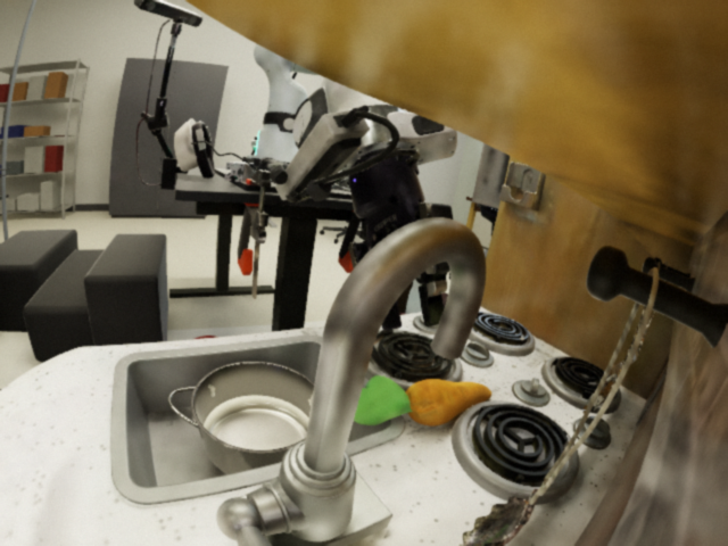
Q1. Does the gap between the lens and the tap spout located at (396, 256) exceed 6.4 centimetres? True or false?
A1. true

Q2. Does the gap between the lens and the carrot plush toy located at (456, 398) exceed 18 centimetres? True or false?
A2. true

Q3. Does the gap between the lens and the spot at pixel (404, 336) exceed 20 centimetres? True or false?
A3. true

Q4. Does the gap between the lens and the spot at pixel (416, 240) exceed 19 centimetres? True or false?
A4. false

Q5. Does the gap between the lens and the tap lever located at (258, 511) exceed 20 centimetres? True or false?
A5. false

Q6. Does the gap between the lens and the spot at pixel (254, 455) exceed 10 centimetres? True or false?
A6. true

Q7. I'd like the distance from the camera to the spot at pixel (588, 510). Answer in centimetres.
A7. 17.5 centimetres

